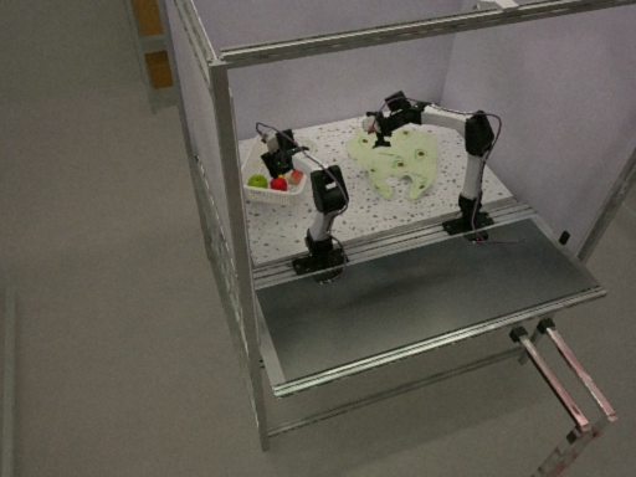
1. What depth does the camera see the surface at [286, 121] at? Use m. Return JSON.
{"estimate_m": 2.46}
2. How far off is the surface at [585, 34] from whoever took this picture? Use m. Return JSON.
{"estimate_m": 1.73}
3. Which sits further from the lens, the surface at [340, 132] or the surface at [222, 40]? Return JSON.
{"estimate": "surface at [340, 132]"}
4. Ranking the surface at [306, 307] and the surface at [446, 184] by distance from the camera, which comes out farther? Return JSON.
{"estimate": "surface at [446, 184]"}
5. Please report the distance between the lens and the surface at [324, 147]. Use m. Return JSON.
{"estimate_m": 2.41}
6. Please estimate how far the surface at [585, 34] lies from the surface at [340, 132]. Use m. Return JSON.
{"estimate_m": 1.07}
